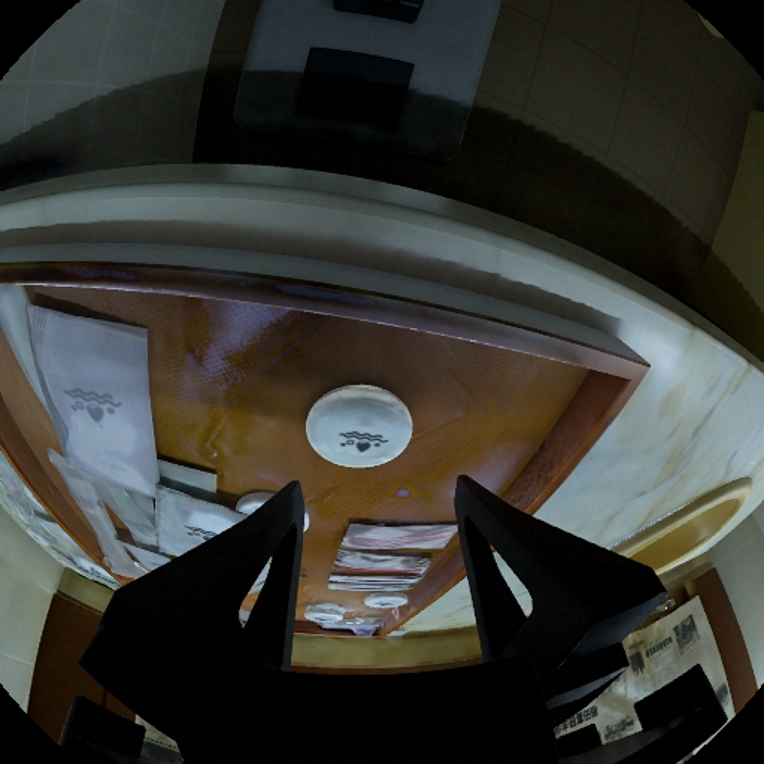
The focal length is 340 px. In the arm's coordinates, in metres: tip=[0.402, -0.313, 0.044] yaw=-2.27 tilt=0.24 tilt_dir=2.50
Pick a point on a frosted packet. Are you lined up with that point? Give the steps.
Frosted packet: pixel (75, 484)
Going straight down, the gripper lands at: (376, 439)
Offset right in the image: about -0.222 m
Offset up in the image: about -0.057 m
Image right, in the arm's axes = (cos(yaw), sin(yaw)) = (cos(-2.27), sin(-2.27)) = (-0.644, -0.765)
Image up, in the arm's axes = (-sin(yaw), cos(yaw)) = (0.765, -0.644)
Move = offset right * image right + offset up * image up = -0.222 * (-0.644, -0.765) + (-0.057) * (0.765, -0.644) = (0.099, 0.207) m
Target = tip + move = (0.402, -0.313) + (0.099, 0.207) = (0.501, -0.106) m
Distance to move = sqrt(0.099^2 + 0.207^2) = 0.229 m
Lined up (within 0.02 m)? 0.229 >= 0.02, so no
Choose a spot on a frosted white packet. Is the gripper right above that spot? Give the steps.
Frosted white packet: pixel (106, 415)
Going straight down, the gripper lands at: (376, 439)
Offset right in the image: about -0.127 m
Offset up in the image: about 0.016 m
Image right, in the arm's axes = (cos(yaw), sin(yaw)) = (cos(-2.27), sin(-2.27)) = (-0.644, -0.765)
Image up, in the arm's axes = (-sin(yaw), cos(yaw)) = (0.765, -0.644)
Move = offset right * image right + offset up * image up = -0.127 * (-0.644, -0.765) + 0.016 * (0.765, -0.644) = (0.094, 0.087) m
Target = tip + move = (0.402, -0.313) + (0.094, 0.087) = (0.496, -0.226) m
Distance to move = sqrt(0.094^2 + 0.087^2) = 0.128 m
Lined up (within 0.02 m)? 0.128 >= 0.02, so no
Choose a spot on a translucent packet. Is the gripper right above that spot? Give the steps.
Translucent packet: pixel (23, 506)
Going straight down, the gripper lands at: (376, 439)
Offset right in the image: about -0.402 m
Offset up in the image: about -0.130 m
Image right, in the arm's axes = (cos(yaw), sin(yaw)) = (cos(-2.27), sin(-2.27)) = (-0.644, -0.765)
Image up, in the arm's axes = (-sin(yaw), cos(yaw)) = (0.765, -0.644)
Move = offset right * image right + offset up * image up = -0.402 * (-0.644, -0.765) + (-0.130) * (0.765, -0.644) = (0.159, 0.391) m
Target = tip + move = (0.402, -0.313) + (0.159, 0.391) = (0.561, 0.078) m
Distance to move = sqrt(0.159^2 + 0.391^2) = 0.422 m
Lined up (within 0.02 m)? 0.422 >= 0.02, so no
